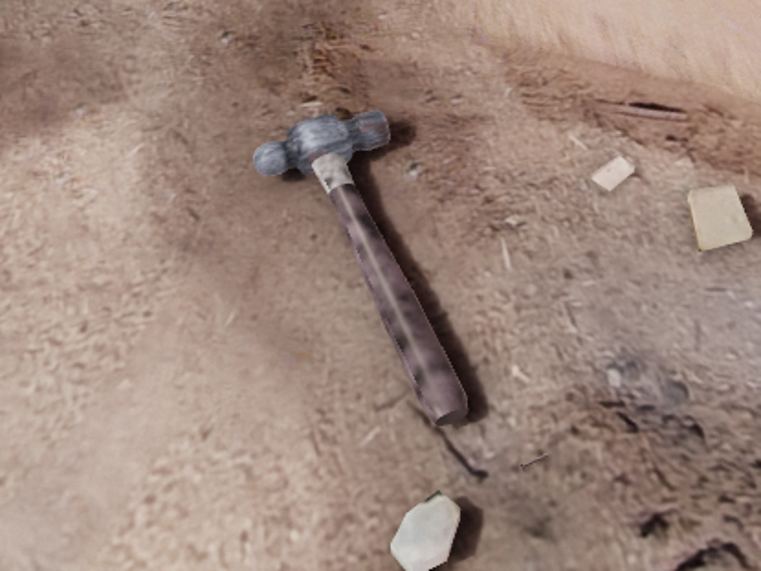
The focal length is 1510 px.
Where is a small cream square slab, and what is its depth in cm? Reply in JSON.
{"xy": [719, 213], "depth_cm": 98.7}
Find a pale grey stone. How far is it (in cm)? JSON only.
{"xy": [411, 540], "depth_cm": 86.4}
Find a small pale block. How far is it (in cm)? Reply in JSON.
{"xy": [606, 175], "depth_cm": 101.5}
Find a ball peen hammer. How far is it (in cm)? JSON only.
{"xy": [327, 142], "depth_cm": 102.0}
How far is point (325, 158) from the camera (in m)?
1.02
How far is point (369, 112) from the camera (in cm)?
103.9
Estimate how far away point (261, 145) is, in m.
1.03
